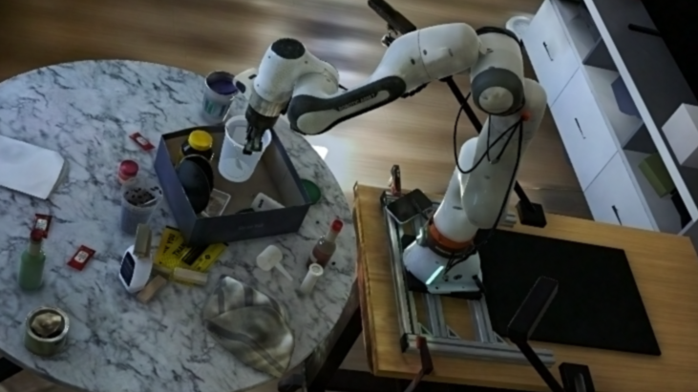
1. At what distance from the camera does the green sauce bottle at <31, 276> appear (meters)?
1.80 meters
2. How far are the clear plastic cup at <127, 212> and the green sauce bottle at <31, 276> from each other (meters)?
0.26 meters
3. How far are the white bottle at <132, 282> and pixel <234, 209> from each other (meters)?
0.38 meters
